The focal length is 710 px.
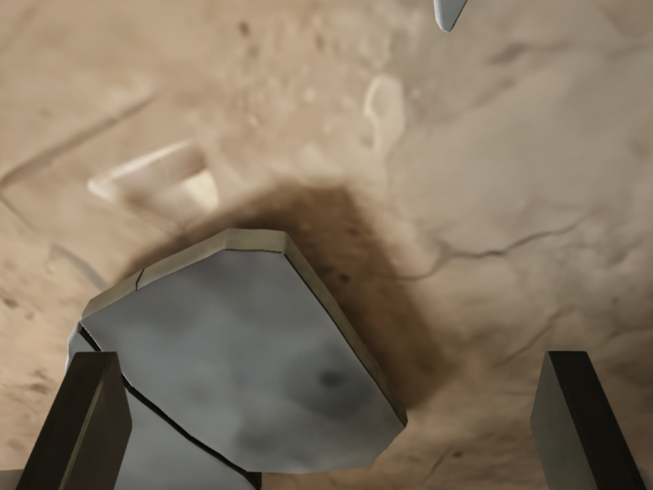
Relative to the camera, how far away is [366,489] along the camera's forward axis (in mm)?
562

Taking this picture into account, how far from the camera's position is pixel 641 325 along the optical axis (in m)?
0.441

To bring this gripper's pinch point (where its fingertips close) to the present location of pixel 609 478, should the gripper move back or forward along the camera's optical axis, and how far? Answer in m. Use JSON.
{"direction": "back", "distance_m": 0.043}

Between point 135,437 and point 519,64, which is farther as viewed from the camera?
point 135,437

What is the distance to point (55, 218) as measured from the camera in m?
0.397

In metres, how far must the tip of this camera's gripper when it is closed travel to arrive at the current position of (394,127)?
0.217

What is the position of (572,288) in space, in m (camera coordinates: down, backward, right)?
(0.026, -0.422, 0.147)

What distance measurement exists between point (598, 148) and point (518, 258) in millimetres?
79

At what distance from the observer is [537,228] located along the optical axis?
394mm

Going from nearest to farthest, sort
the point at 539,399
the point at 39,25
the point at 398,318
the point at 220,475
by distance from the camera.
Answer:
the point at 539,399
the point at 39,25
the point at 398,318
the point at 220,475

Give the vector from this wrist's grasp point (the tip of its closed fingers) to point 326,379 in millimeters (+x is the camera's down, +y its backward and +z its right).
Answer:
(59, -263, -1)

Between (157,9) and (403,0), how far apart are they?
111mm

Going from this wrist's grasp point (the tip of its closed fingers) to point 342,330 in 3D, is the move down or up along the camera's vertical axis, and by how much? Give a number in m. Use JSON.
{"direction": "down", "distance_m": 0.026}

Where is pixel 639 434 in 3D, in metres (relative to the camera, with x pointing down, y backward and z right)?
(0.137, -0.510, 0.226)

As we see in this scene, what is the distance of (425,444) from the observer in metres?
0.523

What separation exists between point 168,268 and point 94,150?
0.073 m

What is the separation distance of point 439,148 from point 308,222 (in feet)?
0.273

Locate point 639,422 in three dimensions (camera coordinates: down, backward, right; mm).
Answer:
(126, -502, 223)

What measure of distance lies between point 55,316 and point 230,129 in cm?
18.3

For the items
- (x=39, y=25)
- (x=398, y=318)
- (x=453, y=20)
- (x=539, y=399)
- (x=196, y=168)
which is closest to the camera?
(x=539, y=399)

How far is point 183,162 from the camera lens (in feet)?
1.218

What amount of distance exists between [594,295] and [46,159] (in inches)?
12.69

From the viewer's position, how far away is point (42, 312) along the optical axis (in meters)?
0.444

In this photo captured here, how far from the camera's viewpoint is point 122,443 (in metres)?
0.144

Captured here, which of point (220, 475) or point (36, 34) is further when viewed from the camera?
point (220, 475)

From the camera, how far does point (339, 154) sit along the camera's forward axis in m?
0.366

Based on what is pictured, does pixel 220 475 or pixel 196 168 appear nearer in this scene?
pixel 196 168
